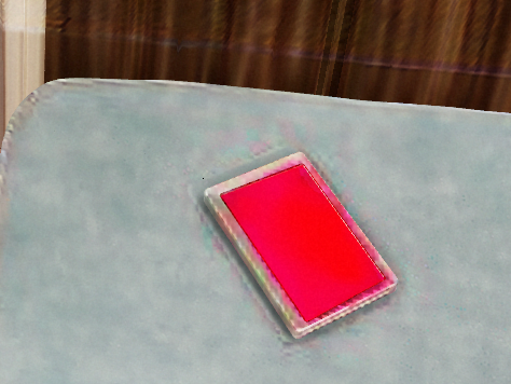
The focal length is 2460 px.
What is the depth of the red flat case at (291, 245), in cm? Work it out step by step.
Physical size ≈ 8.3 cm
Endpoints: (251, 272), (345, 210)
Size in pixels = sqrt((345 - 251)^2 + (272 - 210)^2) = 113 px
Distance = focal length * physical size / size in pixels = 2460 * 8.3 / 113 = 180.7 cm
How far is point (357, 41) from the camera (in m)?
2.168
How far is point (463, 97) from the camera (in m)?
2.223
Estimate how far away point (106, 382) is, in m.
1.663
